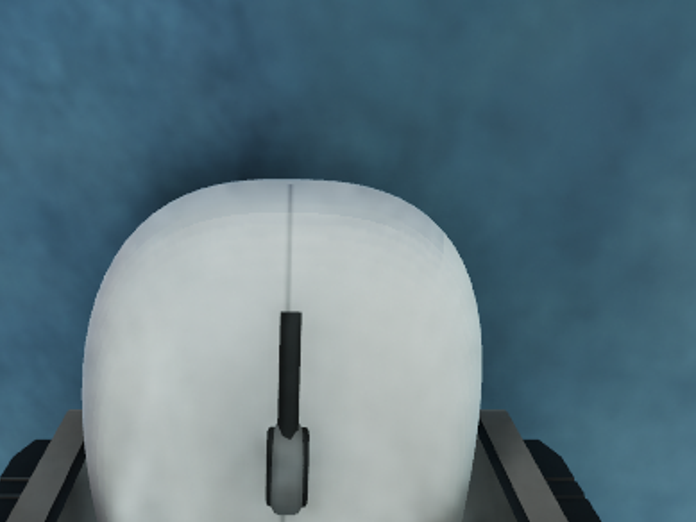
Seen from the camera, pixel column 446, row 399 lies at a depth of 9.7 cm.
Seen from the camera, pixel column 451, row 462 lies at a depth of 9.8 cm.
Seen from the camera, the white computer mouse at column 258, row 362 lies at a depth of 9.3 cm.
Seen from the camera, pixel column 603, row 290 lies at a depth of 14.5 cm.
